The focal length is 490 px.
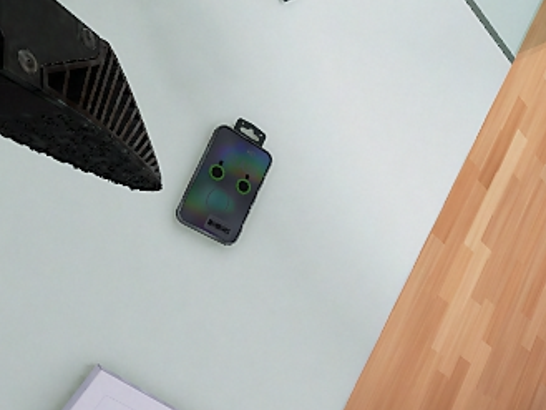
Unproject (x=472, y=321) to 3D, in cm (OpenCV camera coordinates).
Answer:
(69.6, 40.2, 159.0)

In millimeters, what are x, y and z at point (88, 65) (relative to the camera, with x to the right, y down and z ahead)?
(-45, -34, 145)

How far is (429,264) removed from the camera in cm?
153.0

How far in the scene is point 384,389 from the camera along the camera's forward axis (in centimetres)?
141.1

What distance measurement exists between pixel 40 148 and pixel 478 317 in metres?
1.70

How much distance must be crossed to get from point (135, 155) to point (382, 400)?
1433 mm

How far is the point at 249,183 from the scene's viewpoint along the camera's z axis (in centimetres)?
44.8

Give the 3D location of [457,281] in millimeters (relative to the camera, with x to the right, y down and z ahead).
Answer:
(628, 258, 1576)

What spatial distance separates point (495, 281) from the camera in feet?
5.43

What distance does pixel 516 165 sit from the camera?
1.75 m

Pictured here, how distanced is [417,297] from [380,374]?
10.66 inches

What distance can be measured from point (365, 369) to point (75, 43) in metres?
1.40

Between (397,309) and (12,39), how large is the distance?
1.46 metres

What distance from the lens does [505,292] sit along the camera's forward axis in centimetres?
167.2

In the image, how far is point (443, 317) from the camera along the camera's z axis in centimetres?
153.7

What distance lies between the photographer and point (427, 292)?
1.52 metres

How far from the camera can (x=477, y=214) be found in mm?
1642
